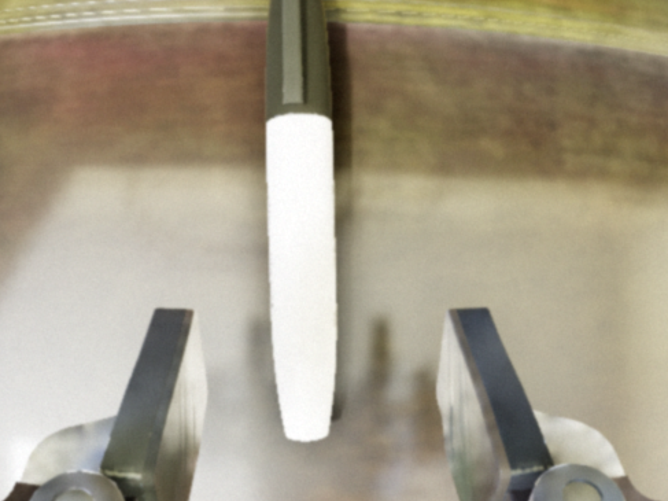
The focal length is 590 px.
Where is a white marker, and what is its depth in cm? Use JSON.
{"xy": [309, 346], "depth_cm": 14.6}
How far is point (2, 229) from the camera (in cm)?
16.9
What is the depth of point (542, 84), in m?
0.17
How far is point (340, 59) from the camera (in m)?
0.17
